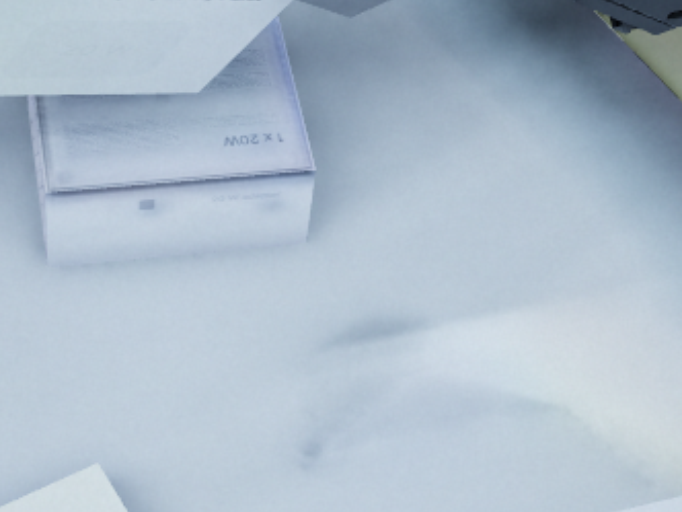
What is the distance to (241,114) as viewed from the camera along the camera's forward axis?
0.71 m

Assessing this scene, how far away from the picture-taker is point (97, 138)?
69.2 centimetres

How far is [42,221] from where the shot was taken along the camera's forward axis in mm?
719

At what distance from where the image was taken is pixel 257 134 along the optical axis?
2.301 feet

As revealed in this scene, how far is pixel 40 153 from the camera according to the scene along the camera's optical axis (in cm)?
68.8

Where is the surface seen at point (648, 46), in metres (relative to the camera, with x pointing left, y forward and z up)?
(-0.121, 0.723, 0.082)

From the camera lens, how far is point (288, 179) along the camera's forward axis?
695 mm

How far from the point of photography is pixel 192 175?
2.250 ft

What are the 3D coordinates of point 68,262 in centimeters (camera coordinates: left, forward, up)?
(10.2, 70.7, -0.2)

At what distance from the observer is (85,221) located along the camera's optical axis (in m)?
0.69

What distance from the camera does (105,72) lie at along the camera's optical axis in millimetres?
567
